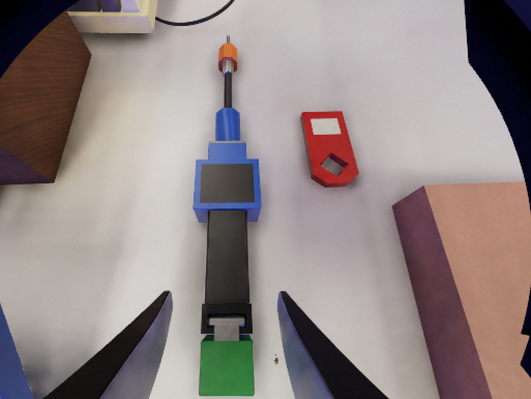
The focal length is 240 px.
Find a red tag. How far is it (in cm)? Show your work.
Position in the image: (333, 142)
Opposite edges: (306, 152), (350, 144)
Apparent size = √((350 − 306)² + (152 − 144)²) = 45 px
Real size ≈ 3.6 cm
Distance = focal length × real size ÷ apparent size = 240 × 3.6 ÷ 45 = 19.2 cm
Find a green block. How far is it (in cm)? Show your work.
Position in the image: (234, 352)
Opposite edges: (199, 355), (253, 355)
Apparent size = 253 − 199 = 54 px
Real size ≈ 2.6 cm
Distance = focal length × real size ÷ apparent size = 240 × 2.6 ÷ 54 = 11.6 cm
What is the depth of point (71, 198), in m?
0.18
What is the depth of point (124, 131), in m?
0.20
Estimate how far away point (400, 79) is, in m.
0.23
